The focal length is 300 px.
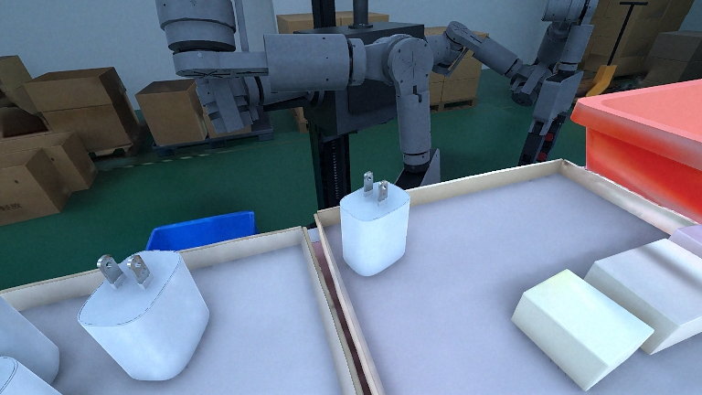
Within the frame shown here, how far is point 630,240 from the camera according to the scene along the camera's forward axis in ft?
0.688

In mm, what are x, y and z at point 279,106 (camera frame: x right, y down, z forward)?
(-181, -229, 753)

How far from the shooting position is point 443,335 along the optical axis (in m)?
0.157

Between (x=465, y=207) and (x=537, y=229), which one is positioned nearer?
(x=537, y=229)

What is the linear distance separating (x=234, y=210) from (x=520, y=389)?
2.358 m

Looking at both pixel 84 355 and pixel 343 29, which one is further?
pixel 343 29

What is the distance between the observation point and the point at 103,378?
144 millimetres

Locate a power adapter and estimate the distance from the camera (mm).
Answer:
[374,224], 165 mm

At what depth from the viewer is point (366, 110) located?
2.736 feet

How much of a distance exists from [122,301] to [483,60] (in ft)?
3.804

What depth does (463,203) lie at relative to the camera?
0.822 feet

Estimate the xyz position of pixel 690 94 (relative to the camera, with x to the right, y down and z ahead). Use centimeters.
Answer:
(32.1, -9.7, 28.3)

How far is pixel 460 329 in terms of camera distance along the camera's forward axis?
0.522ft

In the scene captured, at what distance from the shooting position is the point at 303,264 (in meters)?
0.199

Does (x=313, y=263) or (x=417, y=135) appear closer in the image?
(x=313, y=263)

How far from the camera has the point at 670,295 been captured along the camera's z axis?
14.2cm

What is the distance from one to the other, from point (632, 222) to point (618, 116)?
80 mm
